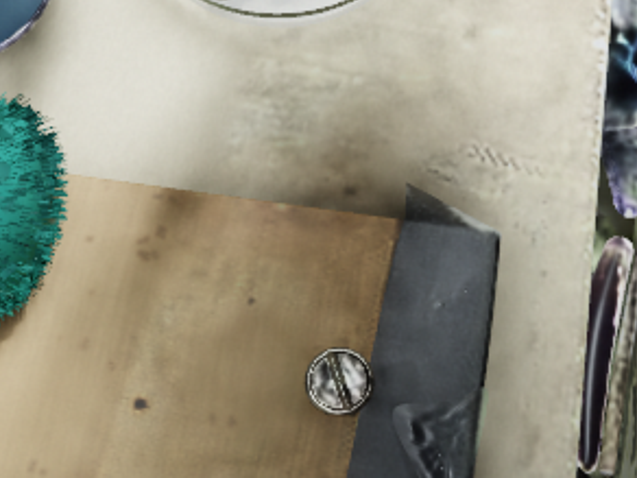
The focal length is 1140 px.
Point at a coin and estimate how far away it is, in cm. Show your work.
Location: (343, 389)
Edge pixels: (305, 381), (374, 381)
Span in the image = 374 - 305 = 69 px
True span ≈ 1.8 cm
Distance from the camera = focal length · true span / span in the image = 1140 · 1.8 / 69 = 29.7 cm
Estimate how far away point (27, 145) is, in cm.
29.6
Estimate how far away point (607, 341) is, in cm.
49.6
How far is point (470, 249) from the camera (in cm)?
31.5
